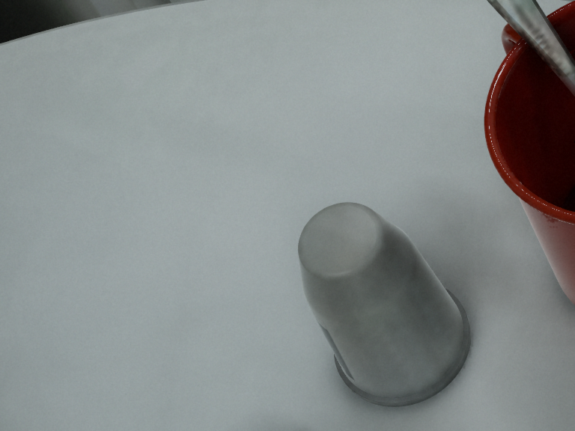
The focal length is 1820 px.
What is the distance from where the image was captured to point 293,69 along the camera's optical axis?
685 mm

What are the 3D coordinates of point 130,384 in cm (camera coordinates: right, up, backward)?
(-5.5, -5.9, -63.5)

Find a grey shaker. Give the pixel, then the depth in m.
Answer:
(374, 337), 0.563 m

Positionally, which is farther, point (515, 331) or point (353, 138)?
point (353, 138)

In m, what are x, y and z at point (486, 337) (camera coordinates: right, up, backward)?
(0.065, -0.040, -0.597)

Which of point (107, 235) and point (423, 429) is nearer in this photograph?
point (423, 429)

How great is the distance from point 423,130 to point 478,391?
108 mm

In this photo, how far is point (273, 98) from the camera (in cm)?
68.1

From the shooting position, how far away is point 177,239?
2.169ft

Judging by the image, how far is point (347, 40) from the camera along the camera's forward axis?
683mm

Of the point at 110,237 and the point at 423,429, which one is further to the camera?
the point at 110,237

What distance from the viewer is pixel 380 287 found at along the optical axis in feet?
1.80

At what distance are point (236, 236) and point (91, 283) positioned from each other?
0.06 meters

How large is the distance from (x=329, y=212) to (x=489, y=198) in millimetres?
89

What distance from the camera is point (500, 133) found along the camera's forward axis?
0.55 m

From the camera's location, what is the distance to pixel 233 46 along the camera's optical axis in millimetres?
701

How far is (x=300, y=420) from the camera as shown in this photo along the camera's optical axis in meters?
0.60
